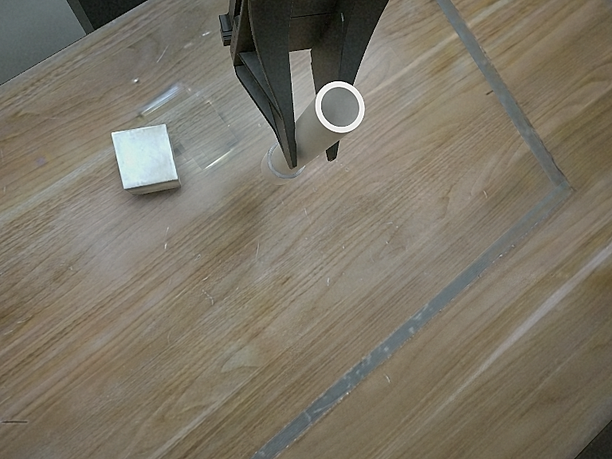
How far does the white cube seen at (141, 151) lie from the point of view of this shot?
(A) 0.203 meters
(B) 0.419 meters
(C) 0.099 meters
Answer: (B)
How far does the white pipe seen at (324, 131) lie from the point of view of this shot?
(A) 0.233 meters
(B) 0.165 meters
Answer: (A)
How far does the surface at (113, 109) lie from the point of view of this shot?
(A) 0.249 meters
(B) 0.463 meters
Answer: (B)
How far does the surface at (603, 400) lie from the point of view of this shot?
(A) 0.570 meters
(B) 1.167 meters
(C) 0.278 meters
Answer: (A)
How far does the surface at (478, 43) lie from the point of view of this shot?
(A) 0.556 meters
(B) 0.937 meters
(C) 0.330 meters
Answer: (A)
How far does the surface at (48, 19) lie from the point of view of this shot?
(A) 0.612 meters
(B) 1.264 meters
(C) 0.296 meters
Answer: (B)
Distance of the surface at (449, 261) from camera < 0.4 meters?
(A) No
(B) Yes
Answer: (A)
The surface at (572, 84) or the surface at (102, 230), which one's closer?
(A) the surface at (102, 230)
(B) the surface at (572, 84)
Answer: (A)
